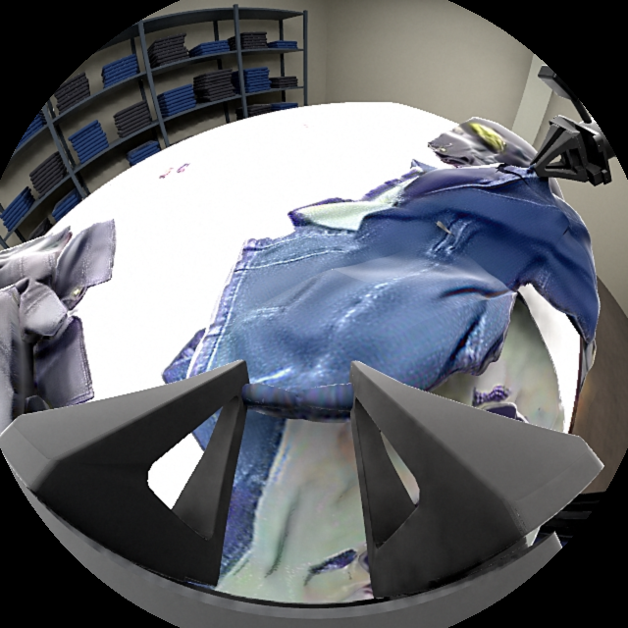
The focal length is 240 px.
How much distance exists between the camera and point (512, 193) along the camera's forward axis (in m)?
0.175

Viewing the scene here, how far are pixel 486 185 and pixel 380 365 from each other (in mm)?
261

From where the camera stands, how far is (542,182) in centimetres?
16.1

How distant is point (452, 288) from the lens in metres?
0.132

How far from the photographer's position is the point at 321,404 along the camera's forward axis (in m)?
0.082

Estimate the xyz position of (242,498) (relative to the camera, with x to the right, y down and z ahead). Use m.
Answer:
(-0.056, 0.145, 0.138)

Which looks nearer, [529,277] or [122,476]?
[122,476]

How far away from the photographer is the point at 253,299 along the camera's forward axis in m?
0.207

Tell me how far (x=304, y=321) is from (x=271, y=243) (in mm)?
177

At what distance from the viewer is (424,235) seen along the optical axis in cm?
22.1

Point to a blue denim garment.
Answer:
(447,294)

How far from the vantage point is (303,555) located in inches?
4.22

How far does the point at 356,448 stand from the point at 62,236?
2.486 feet

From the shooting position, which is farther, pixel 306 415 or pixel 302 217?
pixel 302 217

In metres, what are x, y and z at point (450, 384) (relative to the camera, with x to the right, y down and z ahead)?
(0.123, 0.063, 0.180)

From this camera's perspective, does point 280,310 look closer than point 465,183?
Yes

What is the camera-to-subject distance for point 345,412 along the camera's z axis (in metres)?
0.088

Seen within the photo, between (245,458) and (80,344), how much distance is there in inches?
10.62
